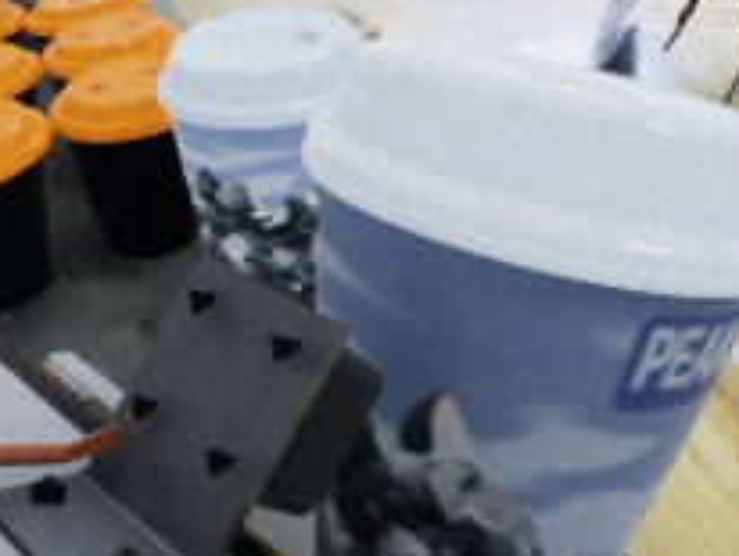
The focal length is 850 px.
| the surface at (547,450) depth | 13.1 centimetres. |
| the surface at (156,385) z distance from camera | 11.1 centimetres. |
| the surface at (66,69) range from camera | 48.0 centimetres. |
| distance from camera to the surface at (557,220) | 11.3 centimetres. |
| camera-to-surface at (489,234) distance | 11.5 centimetres. |
